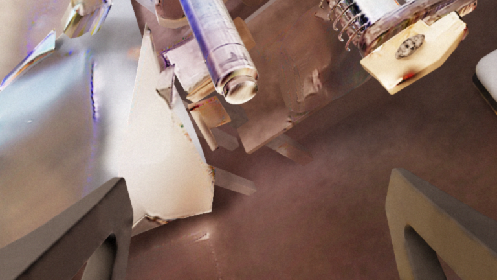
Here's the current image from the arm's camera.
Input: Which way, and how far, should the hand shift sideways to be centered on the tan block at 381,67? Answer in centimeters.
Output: Right: 11.1 centimeters
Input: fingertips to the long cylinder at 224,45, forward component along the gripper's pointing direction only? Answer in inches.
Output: 10.9 inches
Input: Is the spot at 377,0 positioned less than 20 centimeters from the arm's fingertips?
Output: No
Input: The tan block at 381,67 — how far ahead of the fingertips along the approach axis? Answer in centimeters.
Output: 25.3 centimeters
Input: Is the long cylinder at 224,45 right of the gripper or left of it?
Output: Left
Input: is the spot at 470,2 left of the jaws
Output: No
